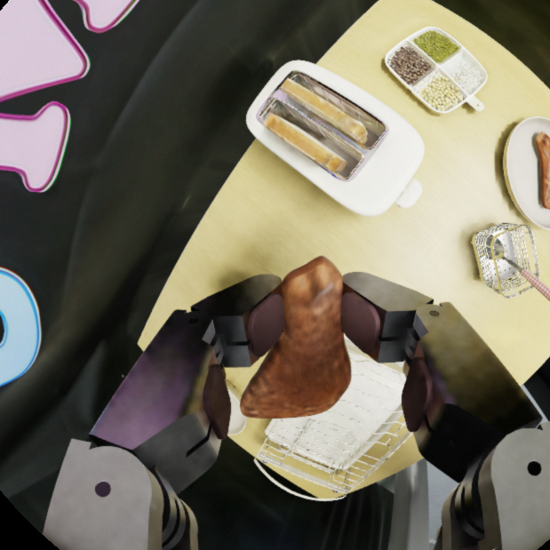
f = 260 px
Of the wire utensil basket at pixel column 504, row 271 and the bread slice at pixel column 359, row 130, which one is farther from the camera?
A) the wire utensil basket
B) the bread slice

A) the wire utensil basket

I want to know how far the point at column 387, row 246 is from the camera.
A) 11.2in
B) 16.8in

B) 16.8in

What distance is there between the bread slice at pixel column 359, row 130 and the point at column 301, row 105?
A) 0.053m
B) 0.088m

B) 0.088m

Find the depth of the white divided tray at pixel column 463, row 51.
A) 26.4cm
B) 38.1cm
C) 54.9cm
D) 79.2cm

A) 26.4cm

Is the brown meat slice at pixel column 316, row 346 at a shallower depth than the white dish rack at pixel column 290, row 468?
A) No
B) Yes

B) Yes

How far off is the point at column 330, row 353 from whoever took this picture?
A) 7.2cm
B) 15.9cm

B) 15.9cm

